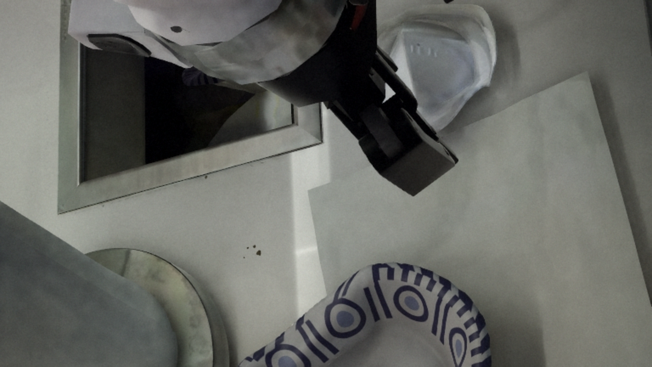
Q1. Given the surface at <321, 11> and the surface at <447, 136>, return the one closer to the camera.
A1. the surface at <321, 11>

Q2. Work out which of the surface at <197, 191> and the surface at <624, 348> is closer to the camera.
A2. the surface at <624, 348>

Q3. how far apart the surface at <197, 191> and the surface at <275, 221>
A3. 0.062 m

